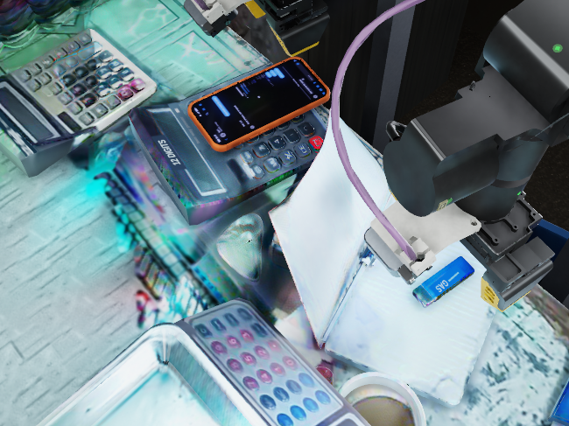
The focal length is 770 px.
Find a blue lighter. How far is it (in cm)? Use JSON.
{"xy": [460, 264], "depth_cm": 77.6}
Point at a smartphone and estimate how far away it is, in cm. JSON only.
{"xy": [223, 132], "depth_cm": 87.1}
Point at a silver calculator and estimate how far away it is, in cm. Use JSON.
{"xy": [93, 72], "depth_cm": 94.7}
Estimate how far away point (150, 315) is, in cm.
77.0
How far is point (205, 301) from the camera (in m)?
0.779
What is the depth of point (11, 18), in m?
0.963
